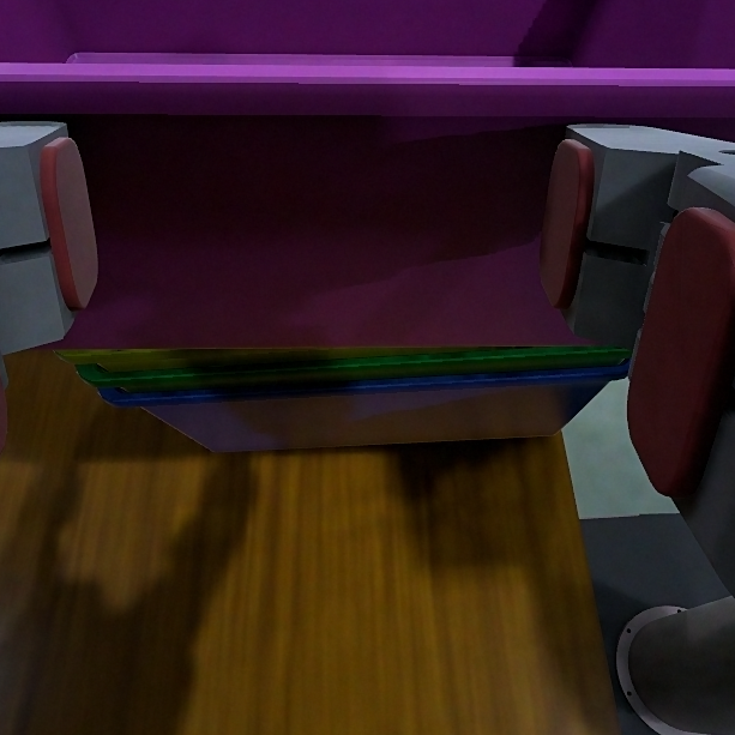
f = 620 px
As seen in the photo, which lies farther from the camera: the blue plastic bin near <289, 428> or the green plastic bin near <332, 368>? The blue plastic bin.
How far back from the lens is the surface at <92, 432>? About 512 millimetres.
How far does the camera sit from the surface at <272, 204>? About 166 millimetres.
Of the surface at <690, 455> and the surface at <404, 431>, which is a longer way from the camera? The surface at <404, 431>.
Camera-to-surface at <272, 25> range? About 321 millimetres.
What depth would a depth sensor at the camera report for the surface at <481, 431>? About 469 millimetres.
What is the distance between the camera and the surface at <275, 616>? About 440 millimetres.
